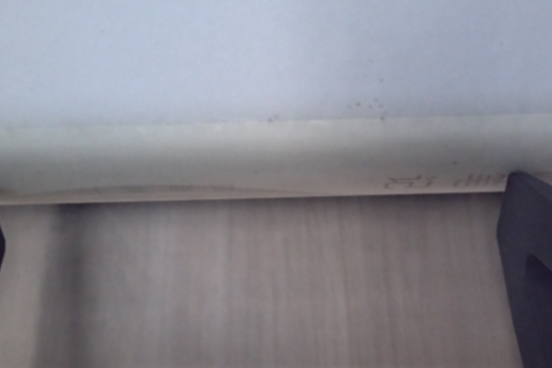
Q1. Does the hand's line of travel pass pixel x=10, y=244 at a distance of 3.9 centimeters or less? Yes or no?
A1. No.

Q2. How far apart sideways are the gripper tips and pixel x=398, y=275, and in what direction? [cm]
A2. 2.9 centimeters to the right.

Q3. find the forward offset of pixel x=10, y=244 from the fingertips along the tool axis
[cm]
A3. About 1.1 centimeters.

